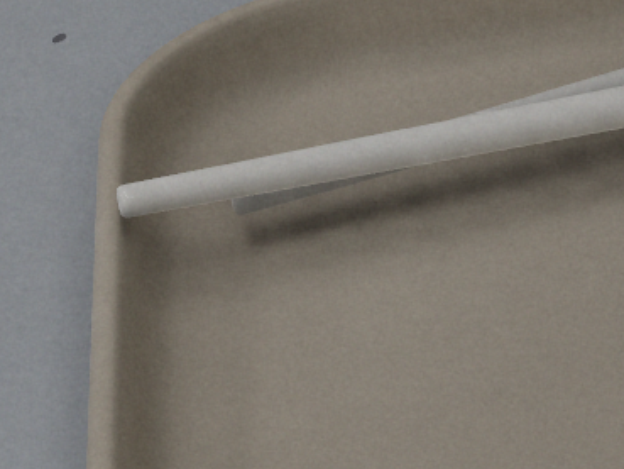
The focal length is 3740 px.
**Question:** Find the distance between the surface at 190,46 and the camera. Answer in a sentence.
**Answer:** The estimated depth of the surface at 190,46 from the camera is 22.1 inches.

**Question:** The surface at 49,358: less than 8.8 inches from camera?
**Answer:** No.

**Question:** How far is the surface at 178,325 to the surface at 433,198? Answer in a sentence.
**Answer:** Measured point to point, the surface at 178,325 and the surface at 433,198 are 1.8 inches apart.

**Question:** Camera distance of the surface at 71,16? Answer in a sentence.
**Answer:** From where the picture was taken, the surface at 71,16 is about 23.9 inches away.

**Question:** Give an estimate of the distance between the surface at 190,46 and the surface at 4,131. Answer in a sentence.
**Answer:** Going straight from the surface at 190,46 to the surface at 4,131 covers 1.4 inches.

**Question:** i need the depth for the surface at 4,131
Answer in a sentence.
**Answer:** In this image, the depth of the surface at 4,131 is roughly 22.8 inches.

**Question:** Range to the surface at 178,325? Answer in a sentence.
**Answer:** From the lens, the surface at 178,325 is about 20.4 inches away.

